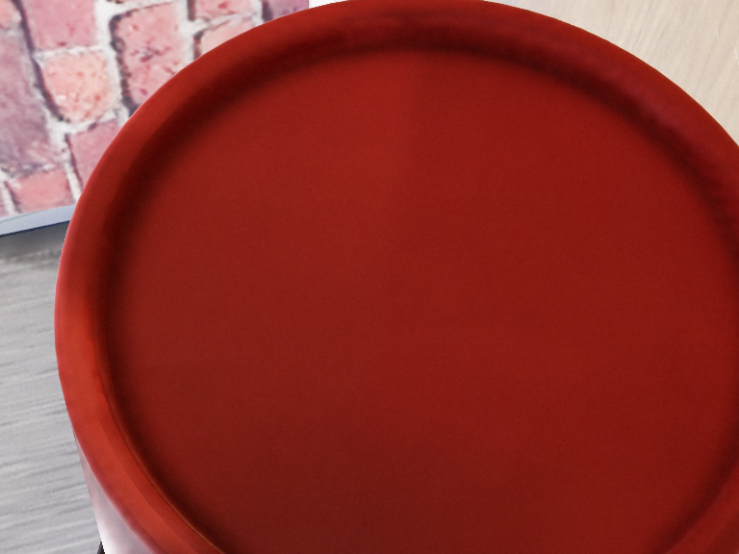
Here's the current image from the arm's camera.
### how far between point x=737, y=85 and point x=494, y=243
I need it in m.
0.398 m

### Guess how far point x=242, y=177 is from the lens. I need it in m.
0.083 m

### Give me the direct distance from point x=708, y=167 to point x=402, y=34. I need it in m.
0.025 m

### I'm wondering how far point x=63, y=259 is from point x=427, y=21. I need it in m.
0.033 m

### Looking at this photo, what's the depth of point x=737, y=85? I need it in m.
0.449 m

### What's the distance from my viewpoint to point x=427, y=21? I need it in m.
0.088 m

